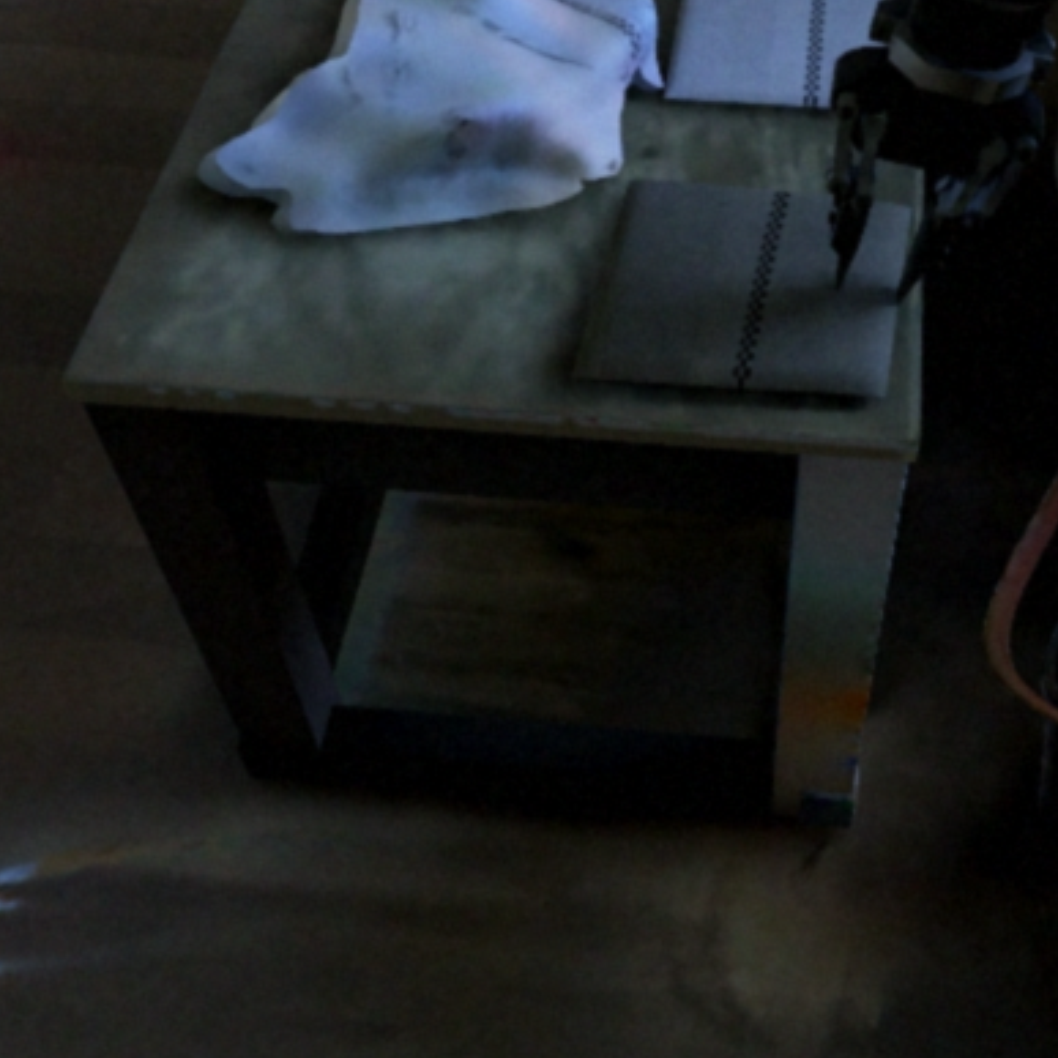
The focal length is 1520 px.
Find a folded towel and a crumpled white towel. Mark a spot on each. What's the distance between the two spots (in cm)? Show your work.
Folded towel: at (703, 277), depth ≈ 74.1 cm
Crumpled white towel: at (416, 64), depth ≈ 77.9 cm
Difference across the image ≈ 18.8 cm
Depth difference = 77.9 − 74.1 = 3.8 cm
Distance = √(difference across the image² + depth difference²) = √(18.8² + 3.8²) = 19.2 cm
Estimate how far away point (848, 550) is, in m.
0.773
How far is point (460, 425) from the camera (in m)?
0.718
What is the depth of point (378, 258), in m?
0.771
